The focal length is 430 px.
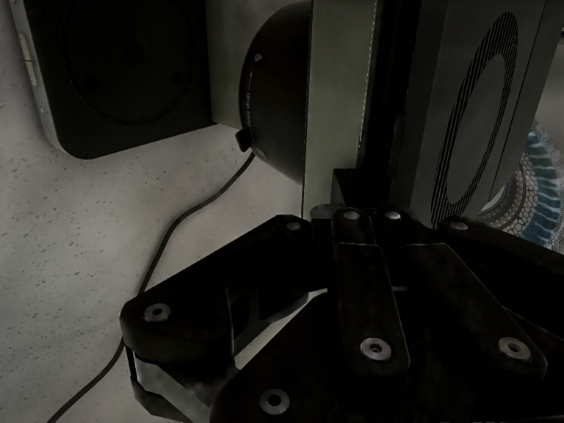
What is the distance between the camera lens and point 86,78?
0.367 metres

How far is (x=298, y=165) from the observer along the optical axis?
0.766ft

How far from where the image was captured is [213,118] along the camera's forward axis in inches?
19.14

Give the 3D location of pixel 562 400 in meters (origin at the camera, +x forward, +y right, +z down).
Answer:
(0.075, 0.050, 0.033)

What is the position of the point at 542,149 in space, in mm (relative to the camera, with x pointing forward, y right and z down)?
(854, 521, -124)

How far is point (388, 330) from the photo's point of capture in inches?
3.17

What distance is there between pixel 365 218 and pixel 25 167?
1.223 ft

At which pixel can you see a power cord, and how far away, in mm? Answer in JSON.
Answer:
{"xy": [160, 249], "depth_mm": 539}

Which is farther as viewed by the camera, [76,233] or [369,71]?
[76,233]

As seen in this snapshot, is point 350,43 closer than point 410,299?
No

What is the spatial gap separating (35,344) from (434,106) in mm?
478

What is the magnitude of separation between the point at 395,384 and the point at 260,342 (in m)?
0.733

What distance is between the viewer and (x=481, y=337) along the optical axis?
8.0cm

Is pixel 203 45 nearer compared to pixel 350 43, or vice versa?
pixel 350 43

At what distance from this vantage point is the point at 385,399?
0.244 ft

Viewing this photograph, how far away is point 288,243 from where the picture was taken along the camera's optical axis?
0.376 feet

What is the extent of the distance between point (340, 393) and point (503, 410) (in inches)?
1.09

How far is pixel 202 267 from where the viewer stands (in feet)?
0.338
